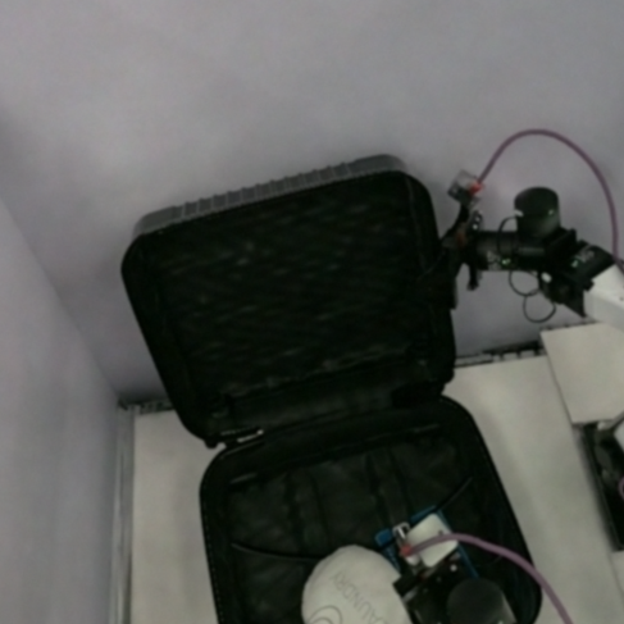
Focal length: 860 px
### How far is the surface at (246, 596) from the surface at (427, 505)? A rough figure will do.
Around 0.3m, point to point.

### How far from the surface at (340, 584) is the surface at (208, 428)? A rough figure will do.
Approximately 0.3m.

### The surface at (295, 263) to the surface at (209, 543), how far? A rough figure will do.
Roughly 0.4m in a straight line.

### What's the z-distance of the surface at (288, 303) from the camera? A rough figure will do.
It's about 1.3m away.

